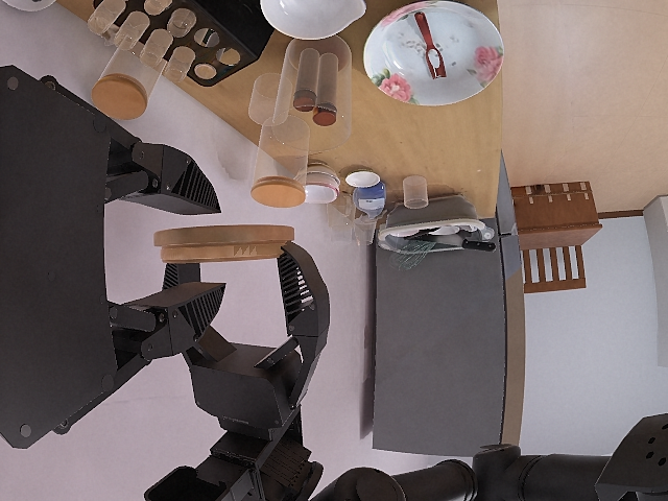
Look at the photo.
<question>In the gripper's frame of reference, is the flowered white plate at x=464, y=63 up or down from the jaws' axis, and how much?</question>
<answer>Move 0.279 m up.</answer>
<question>In this picture, the flowered white plate at x=464, y=63 is left of the gripper or right?</question>
<answer>My answer: right.</answer>
<question>Tool tip moves 0.11 m along its heading. Still short of the flowered white plate at x=464, y=63 afterwards?</question>
<answer>yes</answer>
<question>Which is in closer range of the fingertips, the surface at x=395, y=81 or the surface at x=240, y=405?</question>
<answer>The surface at x=240, y=405 sits closer.</answer>
<question>how far in front of the tool tip is the surface at x=227, y=102, along the approach</question>
<answer>Roughly 0.317 m.</answer>
